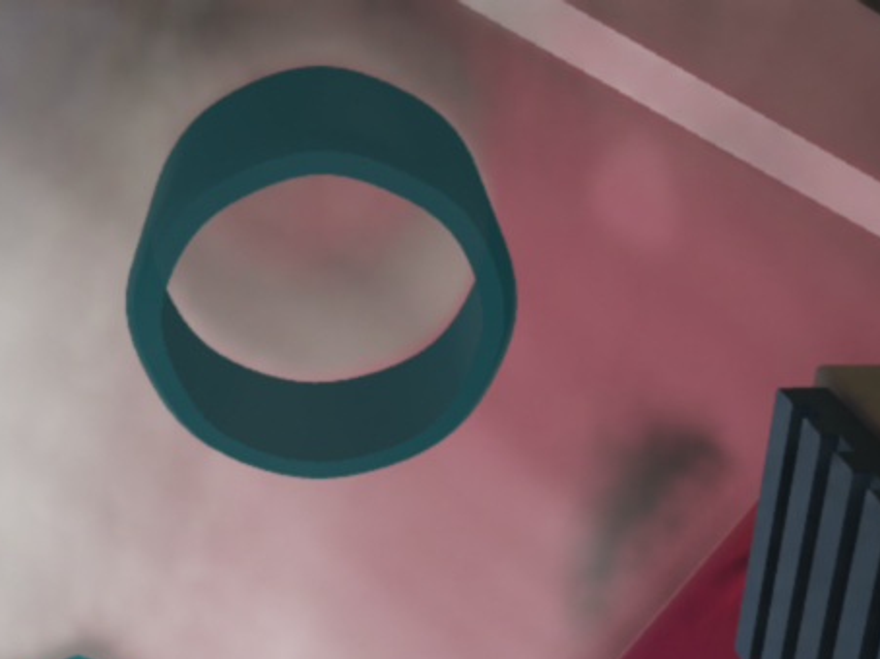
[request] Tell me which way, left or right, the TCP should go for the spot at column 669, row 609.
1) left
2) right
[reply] 2
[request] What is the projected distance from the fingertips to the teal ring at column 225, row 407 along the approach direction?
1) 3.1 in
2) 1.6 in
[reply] 2
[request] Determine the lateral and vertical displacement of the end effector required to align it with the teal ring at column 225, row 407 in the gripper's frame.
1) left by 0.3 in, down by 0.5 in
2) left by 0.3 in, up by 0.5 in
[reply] 1
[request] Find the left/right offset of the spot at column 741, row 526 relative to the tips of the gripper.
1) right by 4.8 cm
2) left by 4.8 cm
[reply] 1
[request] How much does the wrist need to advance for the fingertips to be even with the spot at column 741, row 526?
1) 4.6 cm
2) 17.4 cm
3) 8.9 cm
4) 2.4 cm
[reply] 1
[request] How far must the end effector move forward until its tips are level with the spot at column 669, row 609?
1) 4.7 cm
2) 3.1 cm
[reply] 1
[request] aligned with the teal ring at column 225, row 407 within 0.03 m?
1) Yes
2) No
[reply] 1
